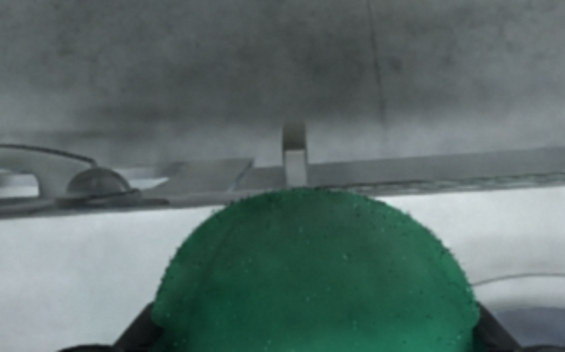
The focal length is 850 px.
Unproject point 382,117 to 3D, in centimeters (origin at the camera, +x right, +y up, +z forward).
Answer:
(8.9, 5.2, 74.8)

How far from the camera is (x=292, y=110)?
74.8 centimetres

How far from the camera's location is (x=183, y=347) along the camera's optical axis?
13.4 cm

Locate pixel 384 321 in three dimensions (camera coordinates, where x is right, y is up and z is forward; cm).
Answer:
(1.6, -2.2, 12.9)

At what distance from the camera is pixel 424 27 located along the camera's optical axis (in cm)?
74.1

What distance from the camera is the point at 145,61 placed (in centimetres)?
74.5

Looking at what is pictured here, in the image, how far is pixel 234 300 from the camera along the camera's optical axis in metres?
0.134

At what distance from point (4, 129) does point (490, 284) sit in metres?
0.564

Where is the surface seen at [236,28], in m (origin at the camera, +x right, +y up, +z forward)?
(-0.041, 0.130, 0.742)

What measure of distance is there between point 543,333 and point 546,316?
0.016 metres

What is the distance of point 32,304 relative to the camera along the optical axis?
307mm

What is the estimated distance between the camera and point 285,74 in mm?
745

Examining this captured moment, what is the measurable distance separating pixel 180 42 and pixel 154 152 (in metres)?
0.100

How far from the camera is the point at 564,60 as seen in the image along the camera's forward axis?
0.742 m

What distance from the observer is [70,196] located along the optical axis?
33.5 cm

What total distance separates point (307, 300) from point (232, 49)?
24.70 inches
